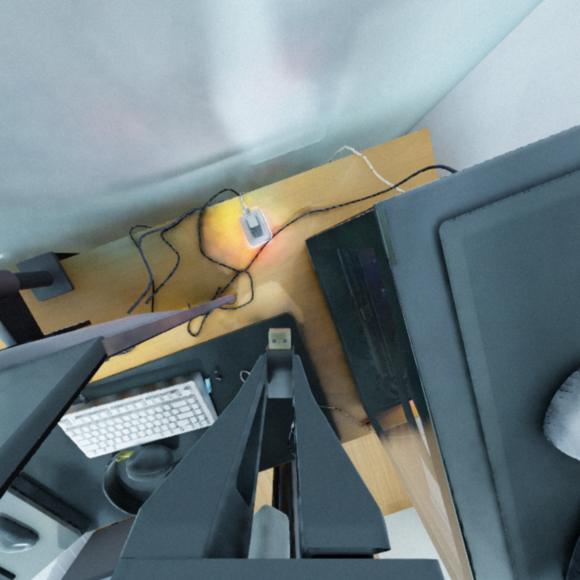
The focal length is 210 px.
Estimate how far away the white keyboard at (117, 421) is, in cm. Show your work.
True span ≈ 32.0 cm
Edge pixels: (68, 435), (209, 396)
Span in pixels = sqrt((209 - 68)^2 + (435 - 396)^2) = 146 px
Distance = focal length * true span / span in pixels = 210 * 32.0 / 146 = 46.0 cm
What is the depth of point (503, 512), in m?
0.152
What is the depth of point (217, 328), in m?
0.498
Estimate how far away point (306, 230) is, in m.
0.466
